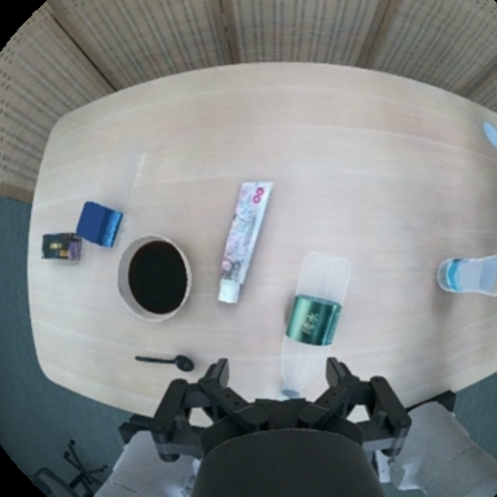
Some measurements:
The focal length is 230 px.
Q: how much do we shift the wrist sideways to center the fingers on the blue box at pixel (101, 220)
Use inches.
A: left 10.8
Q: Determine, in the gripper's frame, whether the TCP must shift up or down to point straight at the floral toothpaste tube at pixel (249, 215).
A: up
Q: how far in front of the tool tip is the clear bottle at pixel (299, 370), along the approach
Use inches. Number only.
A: 3.0
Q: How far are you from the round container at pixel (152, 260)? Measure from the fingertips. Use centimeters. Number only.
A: 22.8
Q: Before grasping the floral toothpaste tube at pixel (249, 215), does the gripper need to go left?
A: Yep
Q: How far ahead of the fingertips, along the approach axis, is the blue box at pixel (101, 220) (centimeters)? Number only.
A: 10.6
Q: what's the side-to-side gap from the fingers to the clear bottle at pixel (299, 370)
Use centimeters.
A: right 3.0
